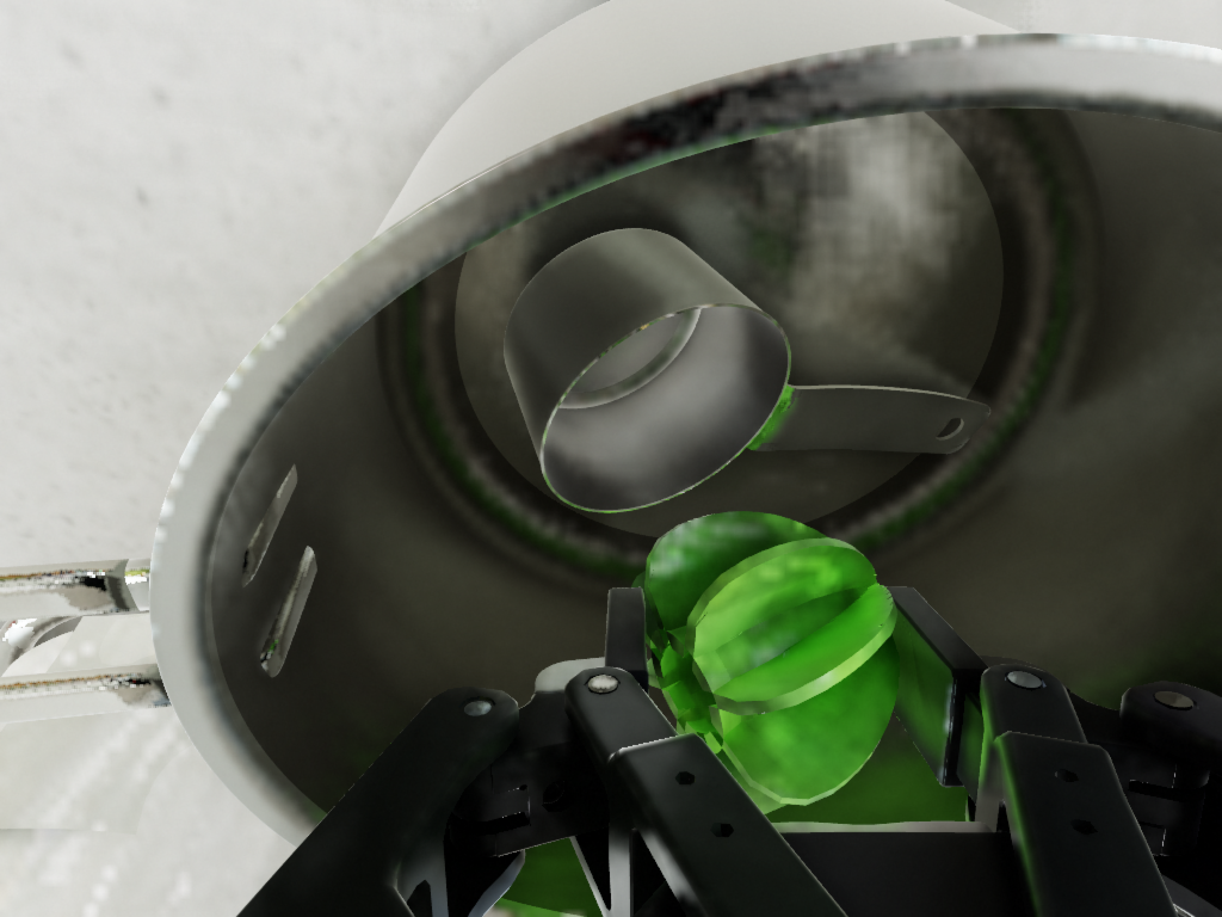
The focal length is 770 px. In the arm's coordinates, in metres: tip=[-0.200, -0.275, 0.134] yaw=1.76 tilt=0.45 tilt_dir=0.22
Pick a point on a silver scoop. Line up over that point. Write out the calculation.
Silver scoop: at (637, 343)
Where the gripper would land: (723, 468)
Gap right in the image ≈ -0.023 m
Gap up in the image ≈ 0.042 m
Image right, in the arm's axes = (cos(yaw), sin(yaw)) = (cos(1.76), sin(1.76)) = (-0.188, 0.982)
Image up, in the arm's axes = (-sin(yaw), cos(yaw)) = (-0.982, -0.188)
Move = gap right × image right + gap up × image up = -0.023 × (-0.188, 0.982) + 0.042 × (-0.982, -0.188) = (-0.037, -0.030) m
Goal = tip + move = (-0.200, -0.275) + (-0.037, -0.030) = (-0.237, -0.305) m
Length of the move = √((-0.037)² + (-0.030)²) = 0.048 m
Lined up before the move (within 0.02 m)? 0.048 ≥ 0.02, so no
